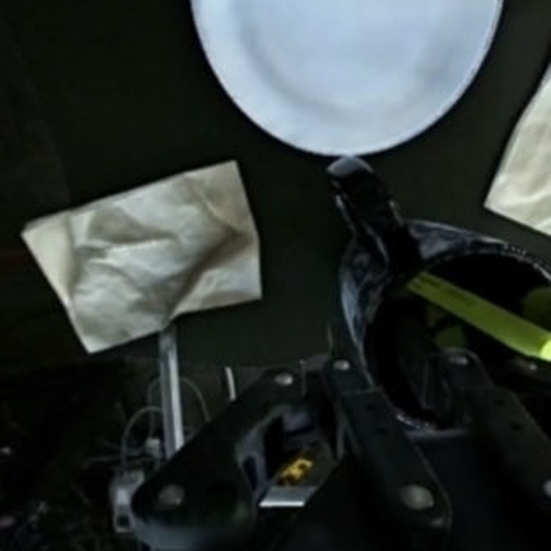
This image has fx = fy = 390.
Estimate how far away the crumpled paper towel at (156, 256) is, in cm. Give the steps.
Physical size ≈ 15.8 cm
Endpoints: (54, 289), (254, 225)
Size in pixels = √((254 − 54)² + (289 − 225)²) = 210 px
Distance from the camera = focal length × physical size / size in pixels = 390 × 15.8 / 210 = 29.3 cm
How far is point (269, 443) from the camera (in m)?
0.123
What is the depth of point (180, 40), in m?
0.255
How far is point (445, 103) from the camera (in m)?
0.263
